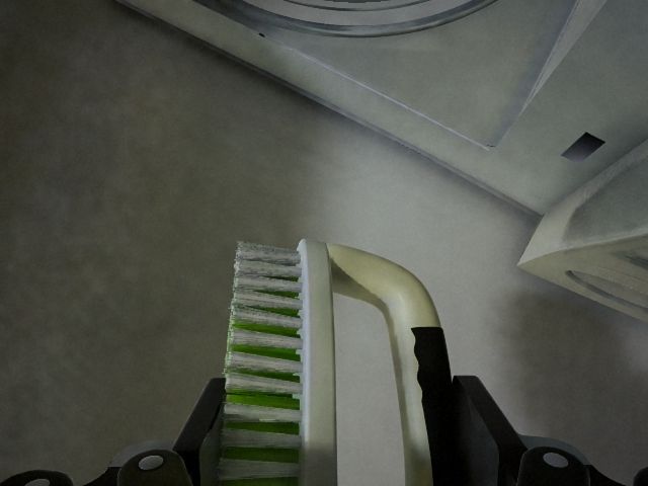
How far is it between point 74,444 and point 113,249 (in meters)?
0.11

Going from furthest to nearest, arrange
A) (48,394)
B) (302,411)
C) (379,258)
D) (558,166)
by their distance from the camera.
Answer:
(48,394) → (558,166) → (379,258) → (302,411)

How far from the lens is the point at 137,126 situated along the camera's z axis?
1.080 feet

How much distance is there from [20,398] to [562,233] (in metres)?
0.30

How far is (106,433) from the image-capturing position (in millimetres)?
282

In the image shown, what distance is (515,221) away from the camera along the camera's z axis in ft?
1.03

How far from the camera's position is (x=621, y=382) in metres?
0.29

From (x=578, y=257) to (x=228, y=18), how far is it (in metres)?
0.23

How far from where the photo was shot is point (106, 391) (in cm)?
28.7

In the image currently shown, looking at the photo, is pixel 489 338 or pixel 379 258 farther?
pixel 489 338

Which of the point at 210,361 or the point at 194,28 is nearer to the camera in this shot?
the point at 210,361

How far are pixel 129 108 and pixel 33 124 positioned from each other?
6.1 centimetres

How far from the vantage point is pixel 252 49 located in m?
0.31

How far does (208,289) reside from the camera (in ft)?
0.99

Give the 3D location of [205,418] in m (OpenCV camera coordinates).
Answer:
(-0.027, 0.040, 0.115)

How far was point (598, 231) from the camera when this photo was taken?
0.22 m

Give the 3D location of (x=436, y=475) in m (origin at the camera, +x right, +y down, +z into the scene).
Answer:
(0.029, 0.060, 0.132)
